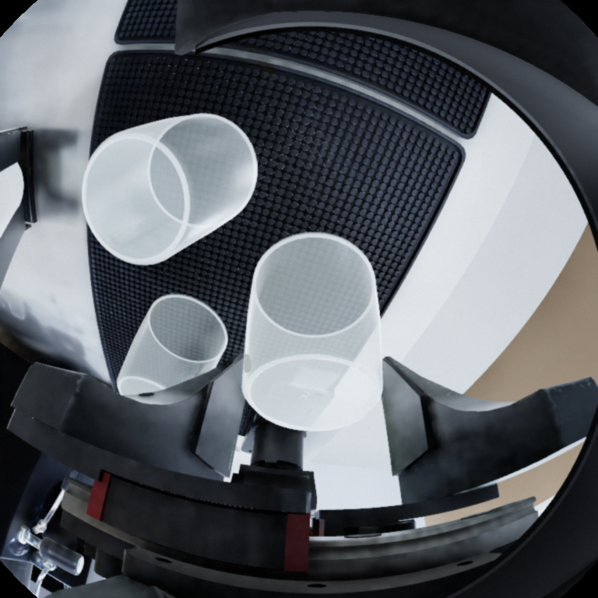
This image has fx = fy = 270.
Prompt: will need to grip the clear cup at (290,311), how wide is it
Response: 6.7 centimeters

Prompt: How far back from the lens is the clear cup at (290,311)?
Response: 12.2 centimeters

